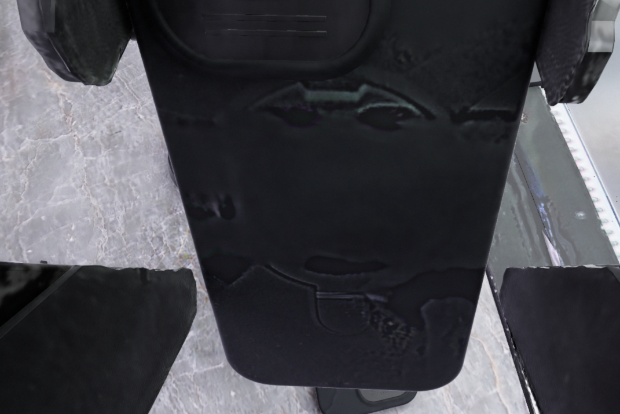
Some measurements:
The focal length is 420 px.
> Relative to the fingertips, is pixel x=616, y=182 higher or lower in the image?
In the image, pixel x=616, y=182 appears higher than the fingertips.
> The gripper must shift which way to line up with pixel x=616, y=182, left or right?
That's right.
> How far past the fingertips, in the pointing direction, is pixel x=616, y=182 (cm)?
Pixel x=616, y=182 is 26.5 cm ahead.
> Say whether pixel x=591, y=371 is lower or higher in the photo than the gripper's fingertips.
In the photo, pixel x=591, y=371 appears lower than the gripper's fingertips.
